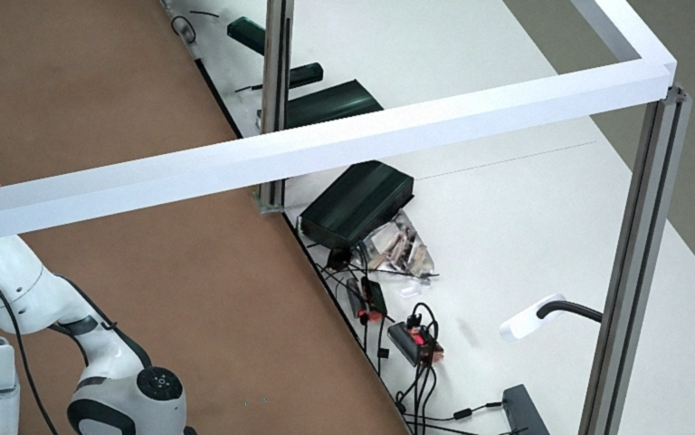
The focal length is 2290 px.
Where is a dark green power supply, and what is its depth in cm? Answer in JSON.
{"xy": [357, 193], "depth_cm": 446.4}
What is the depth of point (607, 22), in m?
2.910
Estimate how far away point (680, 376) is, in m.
4.216
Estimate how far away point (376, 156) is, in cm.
271.1
